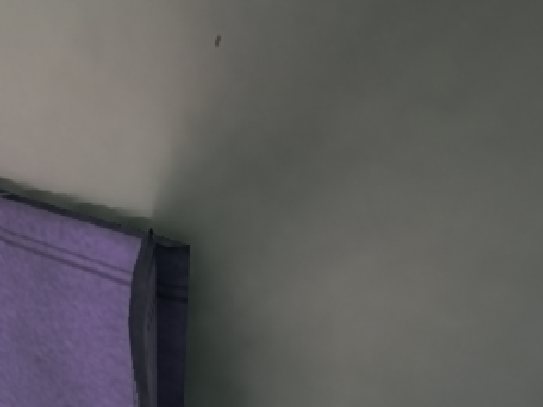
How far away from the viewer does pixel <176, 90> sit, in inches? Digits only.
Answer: 4.6
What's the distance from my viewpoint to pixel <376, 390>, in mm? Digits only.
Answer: 136
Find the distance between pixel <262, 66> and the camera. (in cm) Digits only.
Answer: 11.0
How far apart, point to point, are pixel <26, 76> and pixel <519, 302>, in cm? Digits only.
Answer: 13.9
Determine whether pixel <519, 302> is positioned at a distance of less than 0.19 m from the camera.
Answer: Yes.
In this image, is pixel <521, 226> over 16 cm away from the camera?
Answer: No.
